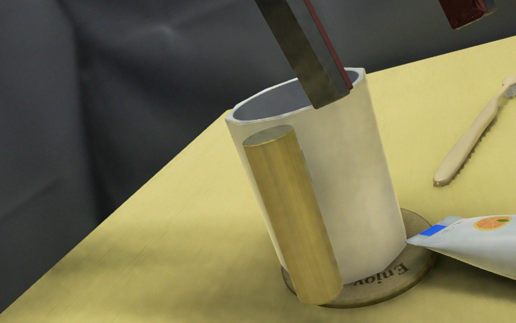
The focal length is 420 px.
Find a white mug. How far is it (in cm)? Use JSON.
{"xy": [347, 227], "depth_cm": 22.7}
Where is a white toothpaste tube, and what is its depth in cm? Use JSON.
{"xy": [456, 236], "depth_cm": 20.8}
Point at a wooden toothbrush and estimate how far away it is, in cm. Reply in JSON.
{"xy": [468, 139], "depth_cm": 33.5}
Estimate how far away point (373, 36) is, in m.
0.697
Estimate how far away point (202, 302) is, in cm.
27.9
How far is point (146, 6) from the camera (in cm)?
91.5
